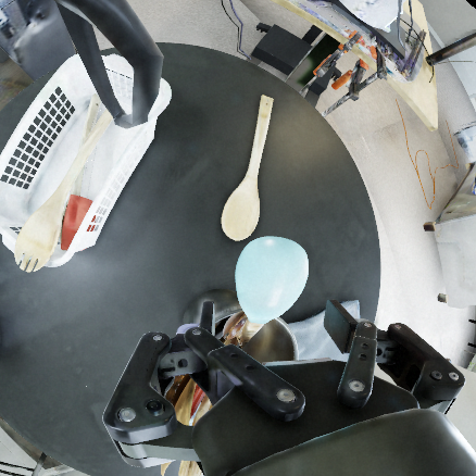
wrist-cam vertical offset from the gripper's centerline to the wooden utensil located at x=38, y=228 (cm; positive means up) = 5.4
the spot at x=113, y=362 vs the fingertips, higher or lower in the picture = lower
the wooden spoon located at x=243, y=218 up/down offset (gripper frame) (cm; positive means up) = 4.0
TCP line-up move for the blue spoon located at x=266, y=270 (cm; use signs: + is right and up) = [-0.2, 2.6]
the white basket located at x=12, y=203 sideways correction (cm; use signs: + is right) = -38.0
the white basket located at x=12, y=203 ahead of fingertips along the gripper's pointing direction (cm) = 14.0
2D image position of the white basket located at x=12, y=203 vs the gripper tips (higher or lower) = higher
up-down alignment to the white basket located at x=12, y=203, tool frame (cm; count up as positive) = 9.6
